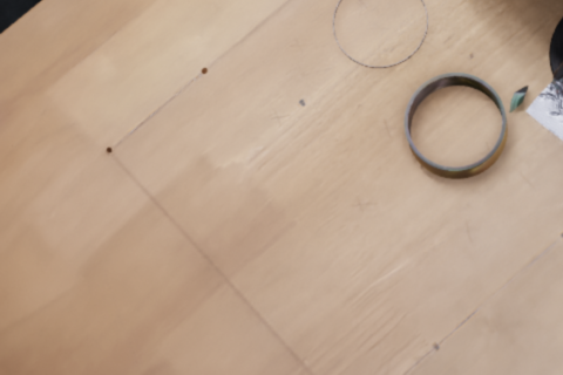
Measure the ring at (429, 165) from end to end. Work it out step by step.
True size ~ 8.6 cm
Endpoints: (439, 75), (473, 176)
Apparent size = sqrt((473 - 439)**2 + (176 - 75)**2) = 107 px
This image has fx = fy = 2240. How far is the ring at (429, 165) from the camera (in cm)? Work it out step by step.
Distance = focal length * true size / apparent size = 2240 * 8.6 / 107 = 180.0 cm
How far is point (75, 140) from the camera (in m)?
1.85
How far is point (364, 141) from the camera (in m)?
1.82
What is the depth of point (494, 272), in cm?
178.0
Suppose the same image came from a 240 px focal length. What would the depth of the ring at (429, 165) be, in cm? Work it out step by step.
Distance = focal length * true size / apparent size = 240 * 8.6 / 107 = 19.3 cm
